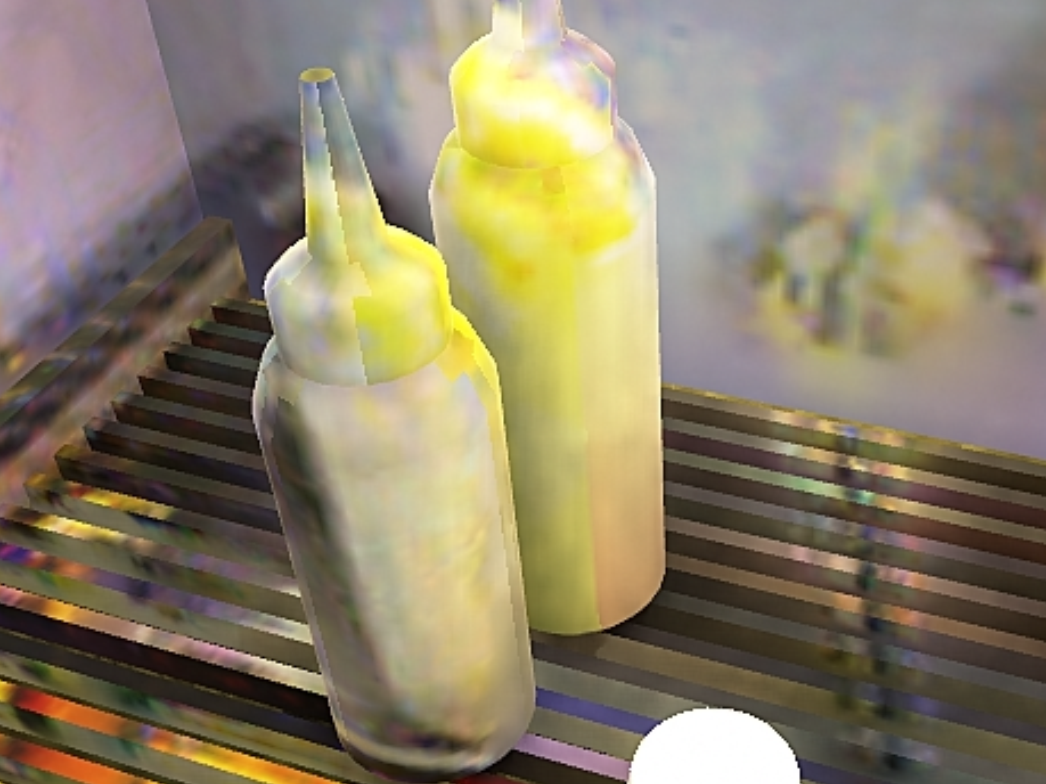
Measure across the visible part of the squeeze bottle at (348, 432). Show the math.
Real span ≈ 5.0 cm
Edge pixels: (263, 455), (500, 393)
Apparent span = √((500 - 263)² + (455 - 393)²) = 245 px
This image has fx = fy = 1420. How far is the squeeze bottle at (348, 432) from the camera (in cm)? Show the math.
Depth = focal length × real span / apparent span = 1420 × 5.0 / 245 = 29.0 cm
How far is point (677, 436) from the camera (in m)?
0.463
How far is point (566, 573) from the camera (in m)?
0.372
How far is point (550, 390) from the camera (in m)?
0.333
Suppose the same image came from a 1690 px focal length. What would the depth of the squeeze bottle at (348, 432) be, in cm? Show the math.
Depth = focal length × real span / apparent span = 1690 × 5.0 / 245 = 34.5 cm
